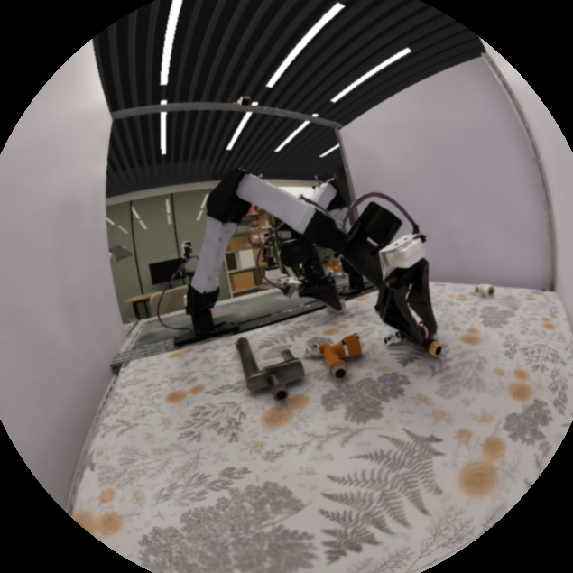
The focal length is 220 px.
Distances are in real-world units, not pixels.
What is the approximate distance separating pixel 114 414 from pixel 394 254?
0.49 metres

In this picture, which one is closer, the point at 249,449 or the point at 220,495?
the point at 220,495

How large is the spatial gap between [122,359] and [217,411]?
42.1 cm

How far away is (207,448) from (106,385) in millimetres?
398

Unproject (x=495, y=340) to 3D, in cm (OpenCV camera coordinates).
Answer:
(38.5, 9.9, 25.9)

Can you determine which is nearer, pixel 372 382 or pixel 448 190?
pixel 372 382

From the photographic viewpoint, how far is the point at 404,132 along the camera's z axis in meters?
0.73

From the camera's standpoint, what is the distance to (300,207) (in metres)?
0.38

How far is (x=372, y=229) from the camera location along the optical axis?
1.117 ft

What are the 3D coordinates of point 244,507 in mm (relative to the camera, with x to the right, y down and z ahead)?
(-36, 189, 115)

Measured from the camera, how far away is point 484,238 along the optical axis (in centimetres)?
58.1

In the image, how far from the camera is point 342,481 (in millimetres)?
133

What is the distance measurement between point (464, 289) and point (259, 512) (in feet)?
2.73

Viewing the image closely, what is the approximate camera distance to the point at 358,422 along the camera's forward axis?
0.677ft

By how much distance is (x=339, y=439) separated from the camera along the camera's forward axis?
0.19 m

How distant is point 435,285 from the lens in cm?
72.0

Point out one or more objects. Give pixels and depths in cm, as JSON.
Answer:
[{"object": "grey metal faucet", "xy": [251, 371], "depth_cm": 31.7}, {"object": "orange water faucet", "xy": [352, 349], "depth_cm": 34.7}]

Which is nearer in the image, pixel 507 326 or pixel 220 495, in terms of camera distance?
pixel 220 495
